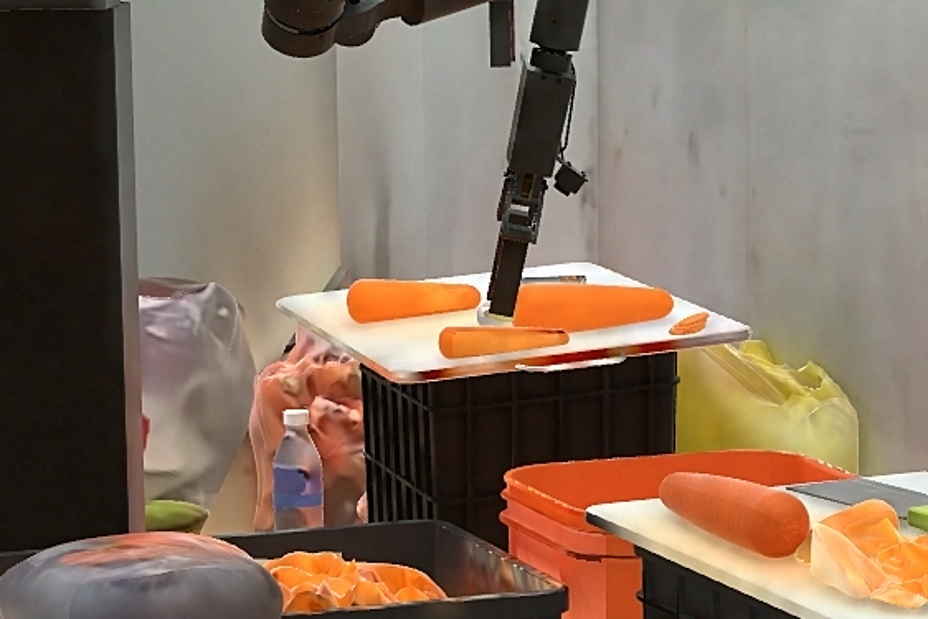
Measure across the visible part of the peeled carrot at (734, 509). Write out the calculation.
True size: about 5.1 cm
Edges: (724, 539), (744, 480)
Size in the image = sqrt((744 - 724)^2 + (539 - 480)^2) = 62 px
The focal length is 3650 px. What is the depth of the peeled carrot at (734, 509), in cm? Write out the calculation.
Distance from the camera = focal length * true size / size in the image = 3650 * 5.1 / 62 = 300.2 cm
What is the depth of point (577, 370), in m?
3.631
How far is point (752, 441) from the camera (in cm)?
379.2
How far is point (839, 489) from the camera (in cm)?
316.1
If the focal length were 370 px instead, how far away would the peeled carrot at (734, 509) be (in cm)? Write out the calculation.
Distance from the camera = focal length * true size / size in the image = 370 * 5.1 / 62 = 30.4 cm
